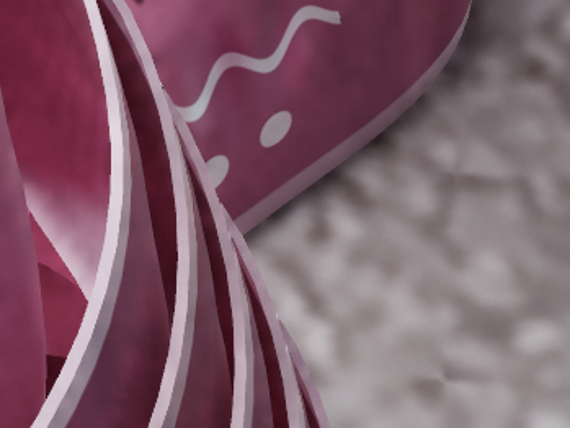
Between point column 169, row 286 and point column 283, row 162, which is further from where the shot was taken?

Point column 283, row 162.

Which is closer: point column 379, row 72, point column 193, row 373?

Point column 193, row 373.

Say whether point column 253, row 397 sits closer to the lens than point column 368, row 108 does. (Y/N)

Y.

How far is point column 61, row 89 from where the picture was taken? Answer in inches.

Approximately 25.6 inches.

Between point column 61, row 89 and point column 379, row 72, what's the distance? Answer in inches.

Approximately 13.7 inches.

